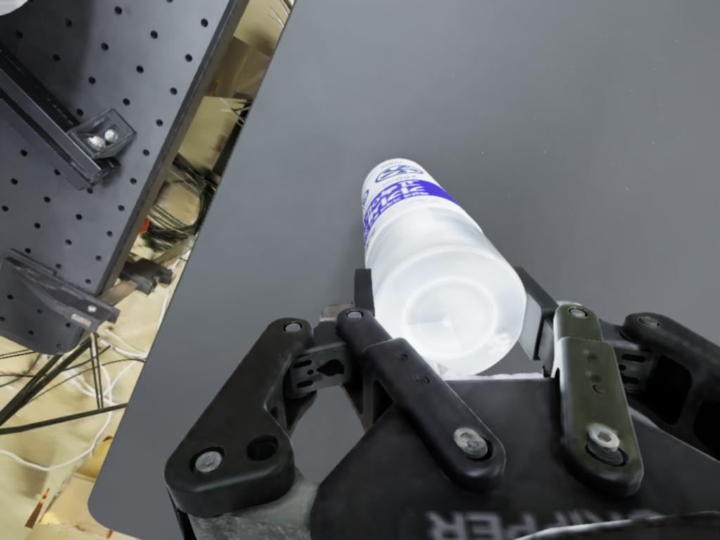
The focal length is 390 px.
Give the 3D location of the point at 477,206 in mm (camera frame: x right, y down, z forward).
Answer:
(117, -64, 393)

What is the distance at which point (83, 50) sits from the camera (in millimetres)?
321

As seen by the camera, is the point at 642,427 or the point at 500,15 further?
the point at 500,15

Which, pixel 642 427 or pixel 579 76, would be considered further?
pixel 579 76

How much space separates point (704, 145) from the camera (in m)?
0.373

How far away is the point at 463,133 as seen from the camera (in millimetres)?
367

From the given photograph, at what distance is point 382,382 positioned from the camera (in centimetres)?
9.4

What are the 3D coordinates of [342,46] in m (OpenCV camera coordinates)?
(-0.015, -0.193, 0.339)

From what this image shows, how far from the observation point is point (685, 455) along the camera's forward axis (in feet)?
0.249

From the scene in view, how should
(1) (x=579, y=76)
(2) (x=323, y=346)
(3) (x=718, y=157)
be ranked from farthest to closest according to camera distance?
(3) (x=718, y=157) → (1) (x=579, y=76) → (2) (x=323, y=346)

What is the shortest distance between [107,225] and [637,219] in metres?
0.523

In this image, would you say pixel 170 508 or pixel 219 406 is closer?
pixel 219 406

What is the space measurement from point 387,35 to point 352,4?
1.45 inches

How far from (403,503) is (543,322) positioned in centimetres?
8.6

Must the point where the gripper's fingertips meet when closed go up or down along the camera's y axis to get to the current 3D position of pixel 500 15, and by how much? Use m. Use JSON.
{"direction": "up", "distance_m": 0.221}

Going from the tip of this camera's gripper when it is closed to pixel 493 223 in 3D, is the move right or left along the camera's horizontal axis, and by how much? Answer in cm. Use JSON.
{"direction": "right", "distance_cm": 10.4}

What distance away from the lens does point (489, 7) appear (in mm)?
329

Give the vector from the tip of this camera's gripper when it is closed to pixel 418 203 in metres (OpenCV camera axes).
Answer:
(-0.005, -0.037, 0.012)

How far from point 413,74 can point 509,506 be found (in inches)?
13.89

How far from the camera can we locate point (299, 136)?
367 mm

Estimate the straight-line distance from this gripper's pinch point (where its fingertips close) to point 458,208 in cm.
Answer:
4.1

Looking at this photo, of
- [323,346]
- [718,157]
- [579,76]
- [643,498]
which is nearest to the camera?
[643,498]

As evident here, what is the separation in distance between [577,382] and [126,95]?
1.275 ft

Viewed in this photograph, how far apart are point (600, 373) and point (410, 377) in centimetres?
4.3

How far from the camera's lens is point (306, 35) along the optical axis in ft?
1.101

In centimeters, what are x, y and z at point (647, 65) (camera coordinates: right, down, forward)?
(25.3, -18.0, 34.7)

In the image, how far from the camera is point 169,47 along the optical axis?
1.052ft
